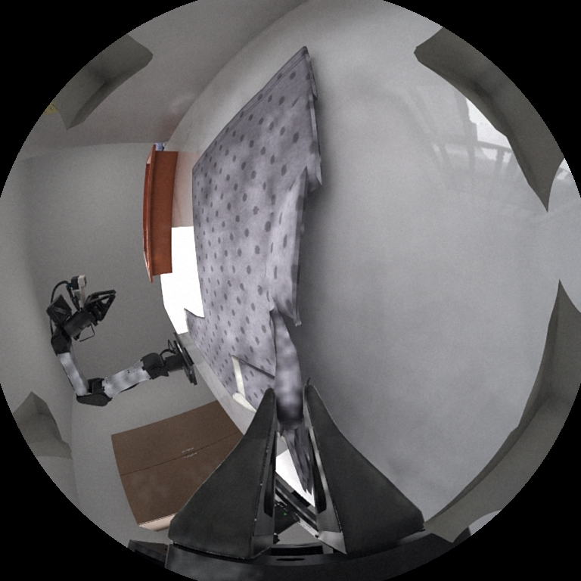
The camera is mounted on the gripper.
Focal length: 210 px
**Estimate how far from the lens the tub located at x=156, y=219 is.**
46.0 centimetres.

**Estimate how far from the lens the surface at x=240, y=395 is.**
29.5 centimetres.

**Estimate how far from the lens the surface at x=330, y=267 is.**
13.6 centimetres.

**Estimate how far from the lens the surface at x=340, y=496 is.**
3.2 centimetres.

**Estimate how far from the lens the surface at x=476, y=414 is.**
6.9 centimetres.

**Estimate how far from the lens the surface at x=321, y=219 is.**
13.4 centimetres.

